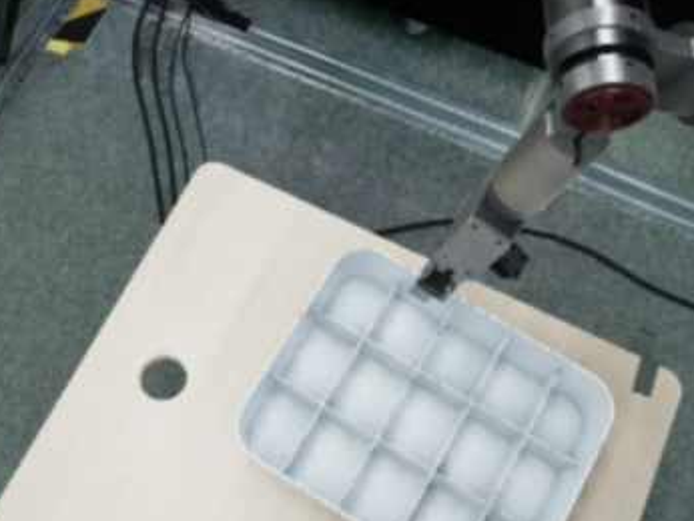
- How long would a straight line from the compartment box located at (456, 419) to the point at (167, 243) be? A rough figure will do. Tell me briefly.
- 0.4 m
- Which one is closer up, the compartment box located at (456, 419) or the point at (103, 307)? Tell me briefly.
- I'd say the compartment box located at (456, 419).
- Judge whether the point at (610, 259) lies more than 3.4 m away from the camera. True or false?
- false
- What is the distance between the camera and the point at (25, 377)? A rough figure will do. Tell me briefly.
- Roughly 1.5 m.
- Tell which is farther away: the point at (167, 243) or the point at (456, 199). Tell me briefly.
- I think the point at (456, 199).
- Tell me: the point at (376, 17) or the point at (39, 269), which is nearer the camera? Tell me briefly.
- The nearer one is the point at (39, 269).
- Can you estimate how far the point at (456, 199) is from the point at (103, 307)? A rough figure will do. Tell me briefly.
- Just about 0.7 m.
